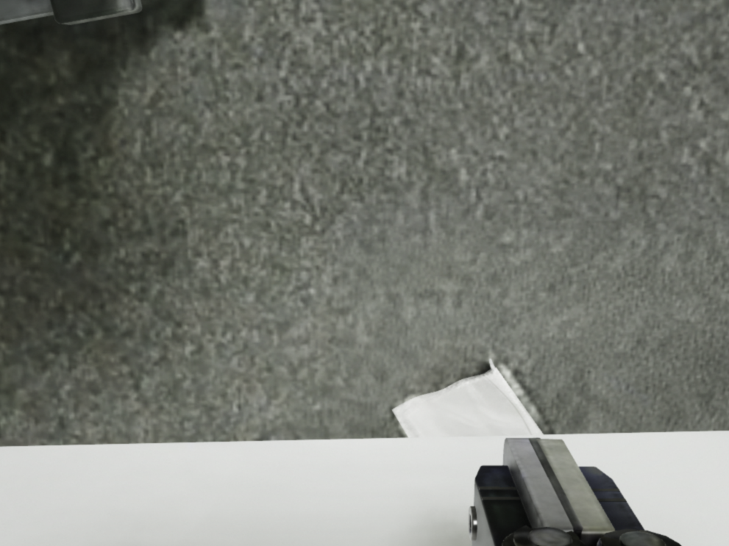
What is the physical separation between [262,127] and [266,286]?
17.7 cm

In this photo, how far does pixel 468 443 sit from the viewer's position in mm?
303

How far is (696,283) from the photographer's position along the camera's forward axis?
1032 mm

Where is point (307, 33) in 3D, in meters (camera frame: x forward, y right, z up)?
(0.922, -0.060, 0.253)

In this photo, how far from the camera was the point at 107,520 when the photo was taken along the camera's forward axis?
249mm

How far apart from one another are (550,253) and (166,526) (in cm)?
81.1

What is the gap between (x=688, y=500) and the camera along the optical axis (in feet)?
0.88

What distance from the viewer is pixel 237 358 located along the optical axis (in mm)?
1003

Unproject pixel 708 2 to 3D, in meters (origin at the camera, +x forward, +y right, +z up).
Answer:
(0.952, 0.374, 0.294)

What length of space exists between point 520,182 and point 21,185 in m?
0.54

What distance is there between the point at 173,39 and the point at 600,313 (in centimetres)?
57.1

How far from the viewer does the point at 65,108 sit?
0.92 m

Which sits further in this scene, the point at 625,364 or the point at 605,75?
the point at 625,364

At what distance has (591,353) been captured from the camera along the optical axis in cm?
104.1

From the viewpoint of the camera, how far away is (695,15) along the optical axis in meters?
0.95

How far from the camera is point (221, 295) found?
98.3cm

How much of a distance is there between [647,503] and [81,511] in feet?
0.55

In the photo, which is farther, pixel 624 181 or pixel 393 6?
pixel 624 181

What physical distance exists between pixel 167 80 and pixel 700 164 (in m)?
0.60

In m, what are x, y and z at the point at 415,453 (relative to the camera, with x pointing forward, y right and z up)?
(0.295, 0.017, -0.061)
